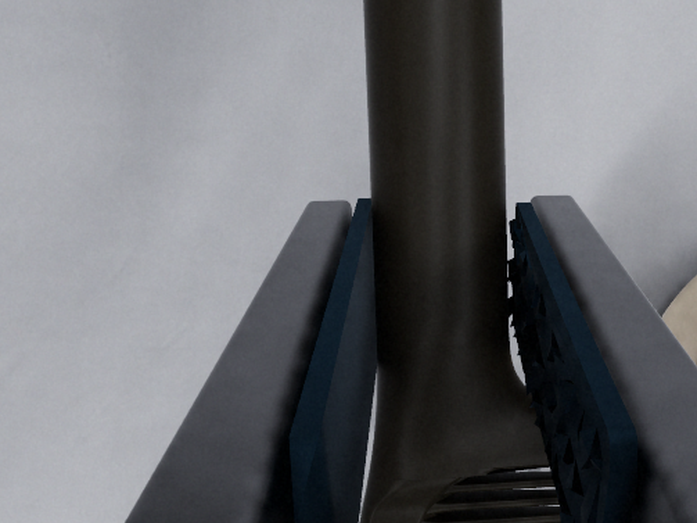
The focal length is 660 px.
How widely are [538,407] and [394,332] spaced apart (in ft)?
0.070

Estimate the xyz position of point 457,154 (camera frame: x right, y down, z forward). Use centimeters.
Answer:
(1.4, -1.3, 8.1)

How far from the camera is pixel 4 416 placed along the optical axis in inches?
8.00

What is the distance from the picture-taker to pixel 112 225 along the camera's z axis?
0.631 ft

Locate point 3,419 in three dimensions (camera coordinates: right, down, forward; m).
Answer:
(-0.096, 0.046, 0.203)

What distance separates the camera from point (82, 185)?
19.0 centimetres

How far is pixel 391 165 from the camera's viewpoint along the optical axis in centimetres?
8.4

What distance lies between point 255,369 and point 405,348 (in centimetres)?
3.4

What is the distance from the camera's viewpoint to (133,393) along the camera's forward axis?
0.202 meters

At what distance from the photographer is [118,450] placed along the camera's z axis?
0.672 feet

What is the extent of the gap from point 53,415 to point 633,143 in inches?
7.29

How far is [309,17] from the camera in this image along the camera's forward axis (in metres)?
0.181

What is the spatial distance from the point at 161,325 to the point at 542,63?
5.11 inches

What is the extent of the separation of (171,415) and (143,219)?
0.058 metres

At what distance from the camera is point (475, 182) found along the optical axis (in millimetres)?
82

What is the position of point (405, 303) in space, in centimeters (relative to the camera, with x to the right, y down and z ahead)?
(0.8, 0.5, 8.3)

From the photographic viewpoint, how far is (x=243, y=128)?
0.613 ft

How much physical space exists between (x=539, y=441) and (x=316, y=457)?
0.167 ft
